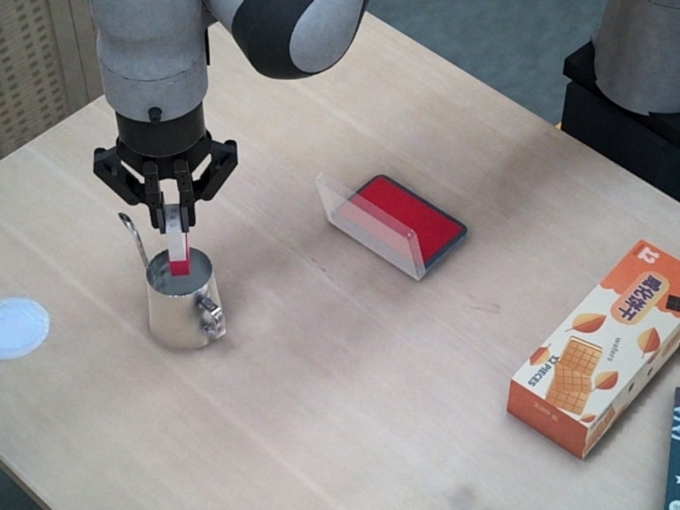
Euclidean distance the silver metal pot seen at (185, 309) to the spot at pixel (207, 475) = 16cm.
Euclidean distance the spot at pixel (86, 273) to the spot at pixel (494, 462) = 46cm.
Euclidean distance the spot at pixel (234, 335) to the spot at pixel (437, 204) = 27cm.
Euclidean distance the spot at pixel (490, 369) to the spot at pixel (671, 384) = 17cm.
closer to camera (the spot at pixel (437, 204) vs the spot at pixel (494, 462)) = The spot at pixel (494, 462).
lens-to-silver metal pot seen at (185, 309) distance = 134cm.
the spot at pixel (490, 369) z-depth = 137cm.
